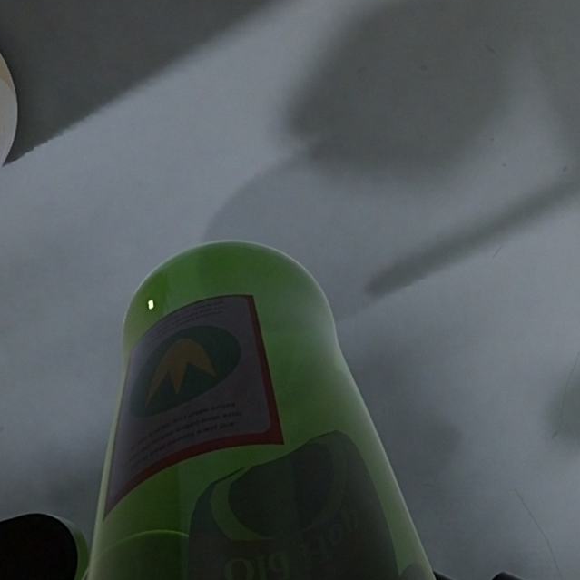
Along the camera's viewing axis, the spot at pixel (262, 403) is 0.13 metres out.
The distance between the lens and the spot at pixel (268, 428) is 0.12 metres.
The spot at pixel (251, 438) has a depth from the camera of 0.12 metres.
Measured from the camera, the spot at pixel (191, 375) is 0.14 metres away.
